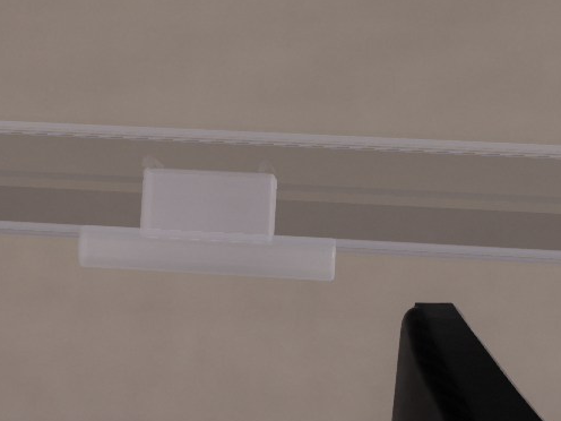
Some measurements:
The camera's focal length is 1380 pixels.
**does the camera sit more than 480 mm from pixel column 286, row 366
Answer yes or no.**
No.

**does the camera sit more than 90 mm from pixel column 439, row 314
Answer yes or no.**
Yes.

**does the camera sit more than 100 mm from pixel column 486, row 404
Answer yes or no.**
Yes.

**does the camera sit more than 600 mm from pixel column 318, row 348
Answer yes or no.**
No.

**does the camera sit more than 600 mm from pixel column 74, row 369
Answer yes or no.**
No.

**does the camera sit more than 550 mm from pixel column 394, row 340
Answer yes or no.**
No.

